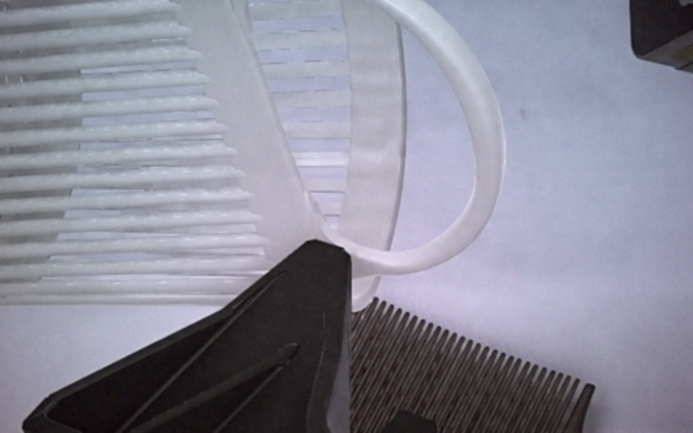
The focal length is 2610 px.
Operator: If I drew a straight line from the dark comb located at (387, 372) to the white plastic basket located at (251, 194), how long would it be?
Robot: 23.0 cm
Operator: Taking the white plastic basket located at (251, 194) as the closer one, how much farther is the dark comb located at (387, 372)?
Robot: 22.2 cm
Operator: Could you check if the spot at pixel (18, 93) is closer to the camera than 31 cm?
Robot: no
Operator: Guess how far the spot at pixel (419, 100) is from the lens.
Robot: 81.9 cm
Operator: How far off is the spot at pixel (382, 315) from whoever took this picture?
Robot: 79.0 cm
Operator: Estimate how far from the lens the spot at pixel (432, 95) is.
Robot: 81.9 cm
